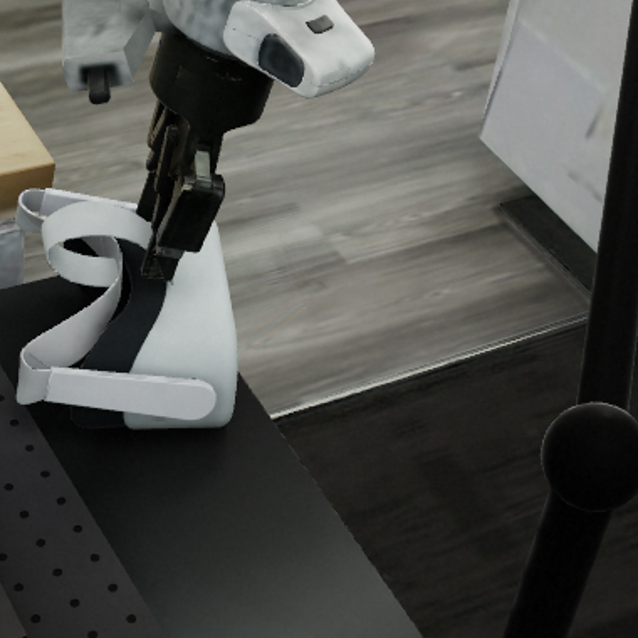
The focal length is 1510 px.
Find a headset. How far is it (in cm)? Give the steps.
Pixel: (145, 383)
Edges: (125, 203), (128, 427)
Apparent size = √((128 − 125)² + (427 − 203)²) = 224 px
Actual size ≈ 15.0 cm
Depth = focal length × actual size ÷ apparent size = 1510 × 15.0 ÷ 224 = 101.1 cm
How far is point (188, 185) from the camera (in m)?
0.900
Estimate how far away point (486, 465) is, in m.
2.192
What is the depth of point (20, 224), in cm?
108.8
